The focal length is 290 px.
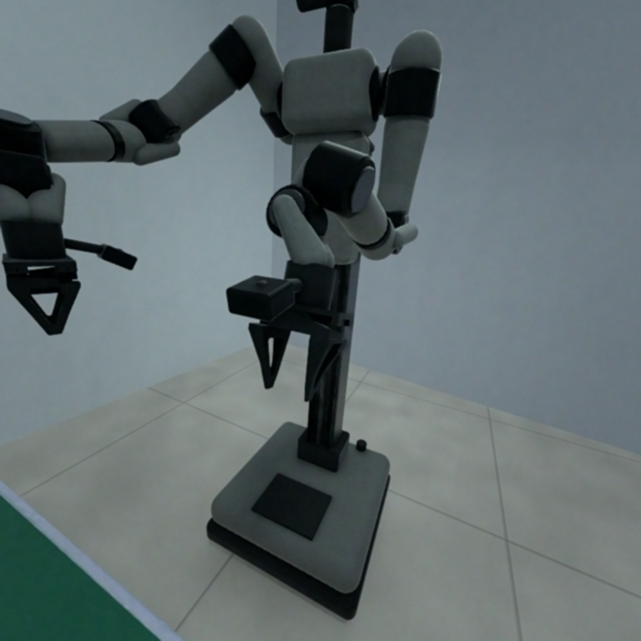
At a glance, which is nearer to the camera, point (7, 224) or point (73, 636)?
point (73, 636)

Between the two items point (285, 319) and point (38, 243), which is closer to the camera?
point (285, 319)

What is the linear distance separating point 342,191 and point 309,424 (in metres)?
0.852

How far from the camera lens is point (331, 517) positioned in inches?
32.92

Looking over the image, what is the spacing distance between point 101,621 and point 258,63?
0.835 meters

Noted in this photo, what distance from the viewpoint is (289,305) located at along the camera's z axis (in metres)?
0.245

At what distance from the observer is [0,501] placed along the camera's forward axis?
25.7cm

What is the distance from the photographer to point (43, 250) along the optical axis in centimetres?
36.2

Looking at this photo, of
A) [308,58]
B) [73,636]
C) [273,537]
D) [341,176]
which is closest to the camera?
[73,636]

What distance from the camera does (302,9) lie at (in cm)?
60.2

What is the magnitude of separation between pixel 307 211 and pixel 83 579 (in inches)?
13.73

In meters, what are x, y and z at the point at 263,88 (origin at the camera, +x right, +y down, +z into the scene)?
(-0.126, -0.512, 0.637)

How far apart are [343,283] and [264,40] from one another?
54.4 cm

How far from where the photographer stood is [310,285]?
0.295 metres

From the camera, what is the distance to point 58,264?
0.358 meters

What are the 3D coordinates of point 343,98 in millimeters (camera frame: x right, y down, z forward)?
(45, -434, 565)

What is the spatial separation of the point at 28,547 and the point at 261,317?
253mm

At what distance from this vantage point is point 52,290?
37.1cm

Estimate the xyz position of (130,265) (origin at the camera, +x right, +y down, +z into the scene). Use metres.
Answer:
(-0.289, -0.083, 0.439)

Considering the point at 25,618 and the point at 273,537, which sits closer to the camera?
the point at 25,618

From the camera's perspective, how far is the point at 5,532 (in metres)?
0.232

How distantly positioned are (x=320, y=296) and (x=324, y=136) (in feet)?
1.630

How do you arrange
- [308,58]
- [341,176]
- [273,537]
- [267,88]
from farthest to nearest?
[273,537]
[267,88]
[308,58]
[341,176]
